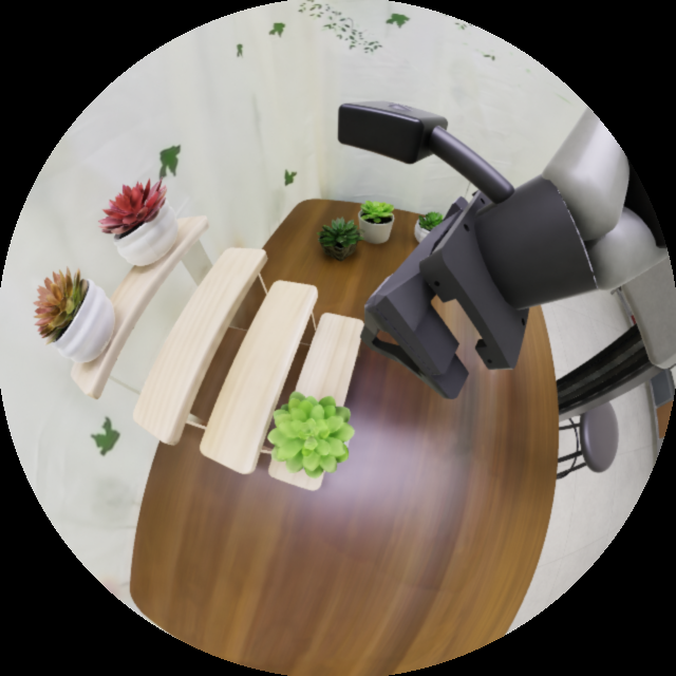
Q1. Give me the depth of the bright green succulent near (370, 216). Use centimetres. Leave out the unit.
A1. 38.8

Q2. what depth is the pink red succulent near (126, 219) at
Use centimetres. Leave out the unit.
A2. 10.9

Q3. Next, the distance between the stool near (592, 417) and the pink red succulent near (126, 219). Use centimetres. Leave out the unit.
A3. 120.1

